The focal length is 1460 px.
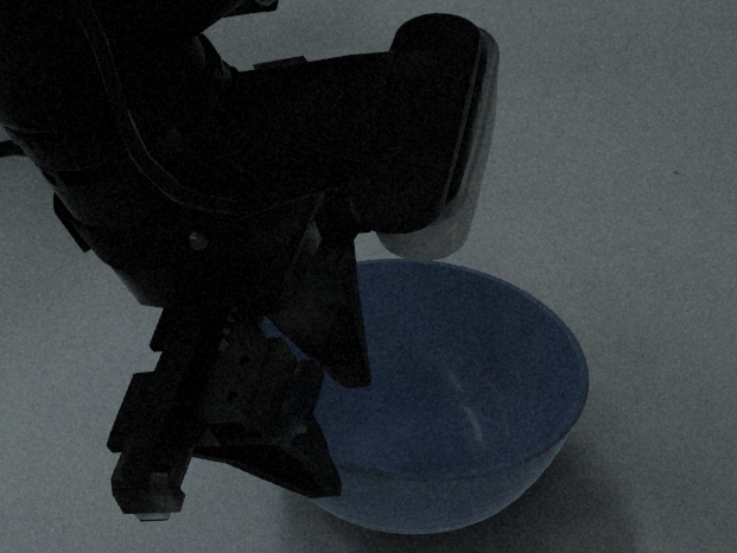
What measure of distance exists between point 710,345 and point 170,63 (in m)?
0.381

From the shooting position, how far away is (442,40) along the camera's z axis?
39.1 centimetres

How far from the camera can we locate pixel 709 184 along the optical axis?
78.7 cm

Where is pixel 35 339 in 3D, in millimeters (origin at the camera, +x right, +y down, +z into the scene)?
(-148, 28, 647)

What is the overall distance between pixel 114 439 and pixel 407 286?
0.728ft

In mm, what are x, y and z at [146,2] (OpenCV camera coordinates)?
(-52, -64, 344)

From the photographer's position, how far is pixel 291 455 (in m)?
0.435

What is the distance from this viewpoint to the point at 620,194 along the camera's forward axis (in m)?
0.774

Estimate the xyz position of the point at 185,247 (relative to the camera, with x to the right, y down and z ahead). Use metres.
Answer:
(-0.048, -0.008, 0.381)

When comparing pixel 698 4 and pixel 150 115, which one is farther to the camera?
pixel 698 4

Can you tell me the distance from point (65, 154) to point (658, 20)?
657 millimetres

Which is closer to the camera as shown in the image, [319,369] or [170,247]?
[170,247]

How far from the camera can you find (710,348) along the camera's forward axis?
669 mm

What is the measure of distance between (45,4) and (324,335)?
18.1 cm

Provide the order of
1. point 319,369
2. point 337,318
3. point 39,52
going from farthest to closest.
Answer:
1. point 337,318
2. point 319,369
3. point 39,52

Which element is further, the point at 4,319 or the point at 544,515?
the point at 4,319

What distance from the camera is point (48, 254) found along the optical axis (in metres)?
0.700

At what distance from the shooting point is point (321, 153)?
0.361m

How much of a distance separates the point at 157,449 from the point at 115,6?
4.47 inches

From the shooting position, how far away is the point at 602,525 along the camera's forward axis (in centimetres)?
57.3

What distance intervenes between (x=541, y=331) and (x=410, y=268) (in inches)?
2.45

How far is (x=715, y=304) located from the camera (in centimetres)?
69.7

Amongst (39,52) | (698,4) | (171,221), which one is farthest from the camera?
(698,4)
